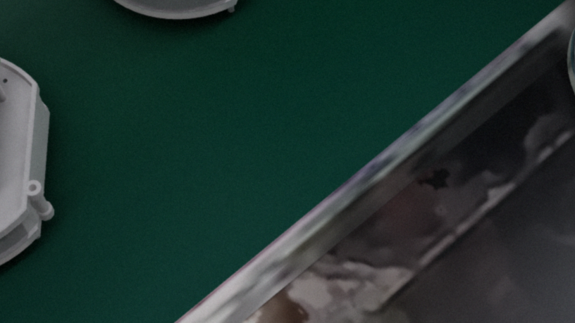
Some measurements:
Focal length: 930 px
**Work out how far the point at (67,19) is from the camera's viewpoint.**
33.6 cm

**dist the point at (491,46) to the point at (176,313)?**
14.6 cm

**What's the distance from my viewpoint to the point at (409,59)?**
33.0 cm

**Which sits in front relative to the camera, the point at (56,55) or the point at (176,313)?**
The point at (176,313)

